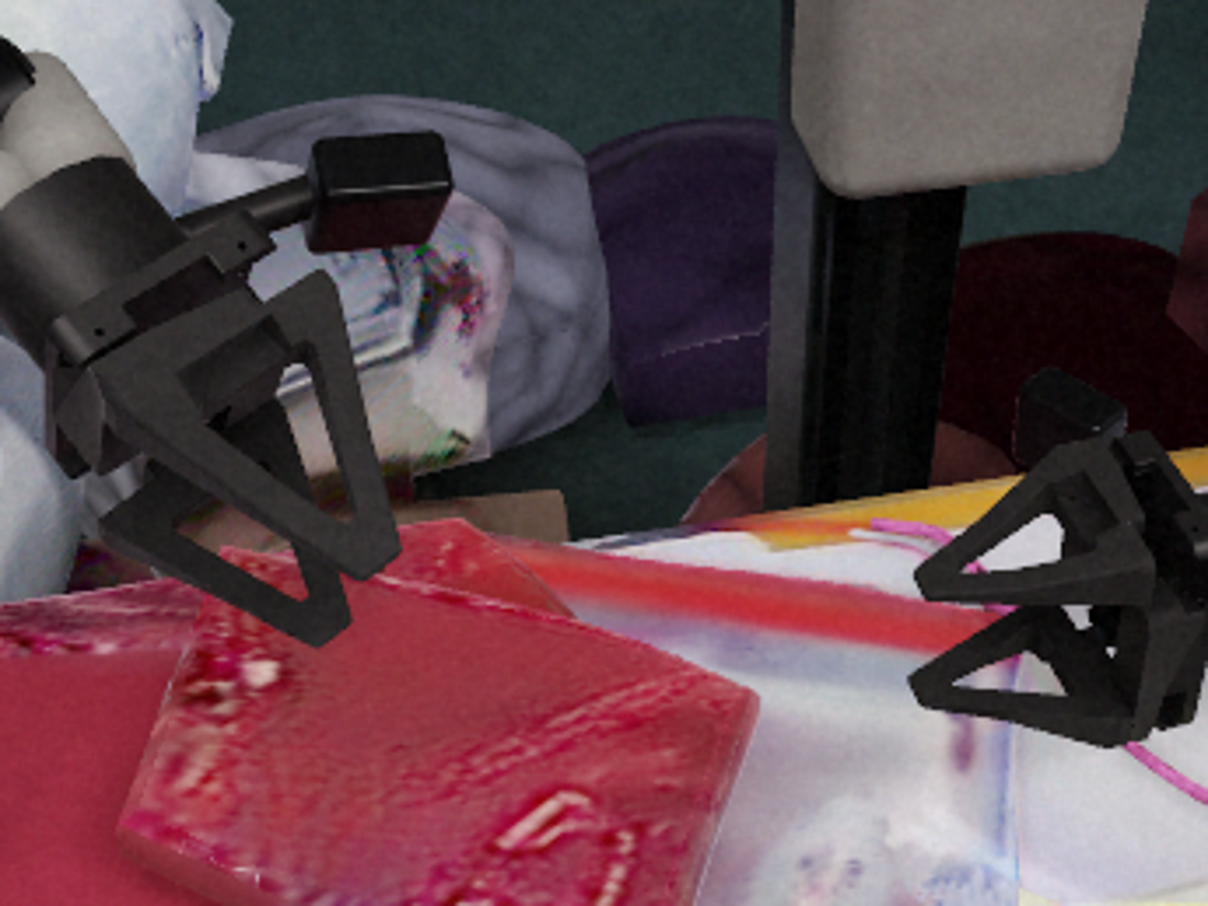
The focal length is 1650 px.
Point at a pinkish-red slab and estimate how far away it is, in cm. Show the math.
Position in the image: (306, 792)
Endpoints: (164, 691), (709, 863)
Size in the image = √((709 - 164)² + (863 - 691)²) = 571 px
True size ≈ 20.2 cm
Depth = focal length · true size / size in the image = 1650 · 20.2 / 571 = 58.4 cm
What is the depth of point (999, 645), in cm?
64.2
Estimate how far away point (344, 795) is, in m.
0.55
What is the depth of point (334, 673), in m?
0.60
